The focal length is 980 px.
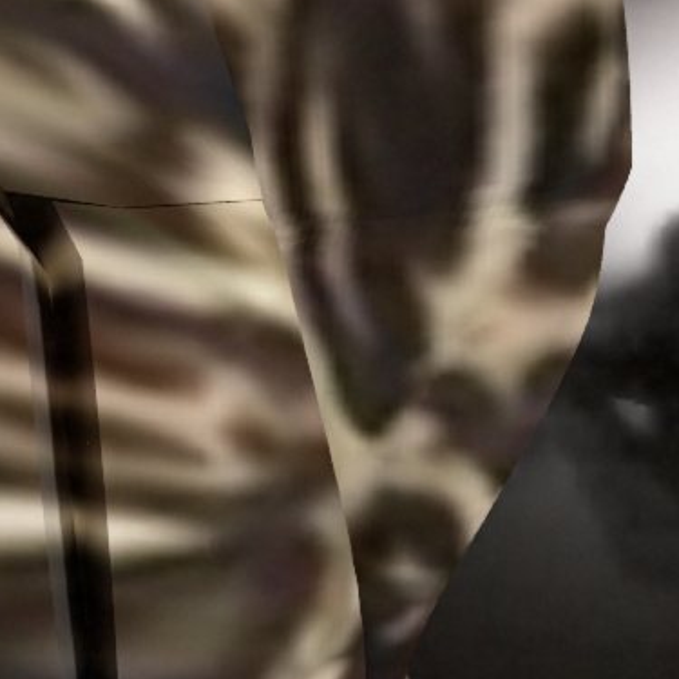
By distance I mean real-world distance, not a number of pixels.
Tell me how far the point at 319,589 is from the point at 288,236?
0.04 m

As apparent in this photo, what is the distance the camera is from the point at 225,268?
97mm

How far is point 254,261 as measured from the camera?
0.324ft

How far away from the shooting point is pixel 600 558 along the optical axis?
0.20 meters

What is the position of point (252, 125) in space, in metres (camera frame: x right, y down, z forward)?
(-0.009, -0.021, 0.099)

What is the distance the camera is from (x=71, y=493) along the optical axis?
109mm

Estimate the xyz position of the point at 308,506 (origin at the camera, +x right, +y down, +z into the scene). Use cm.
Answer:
(-0.3, 1.7, 10.1)

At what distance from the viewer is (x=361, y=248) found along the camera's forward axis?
0.10 m

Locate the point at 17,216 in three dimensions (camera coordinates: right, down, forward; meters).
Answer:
(-0.035, -0.013, 0.106)

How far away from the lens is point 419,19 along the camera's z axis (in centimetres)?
9.1

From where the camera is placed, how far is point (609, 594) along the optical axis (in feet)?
0.66

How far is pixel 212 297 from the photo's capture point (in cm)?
9.7

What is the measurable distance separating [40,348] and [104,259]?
0.042 feet

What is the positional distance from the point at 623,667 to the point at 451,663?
3.5 centimetres

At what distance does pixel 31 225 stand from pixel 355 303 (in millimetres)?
40

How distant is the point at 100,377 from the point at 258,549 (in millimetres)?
24

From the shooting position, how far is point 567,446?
8.00 inches
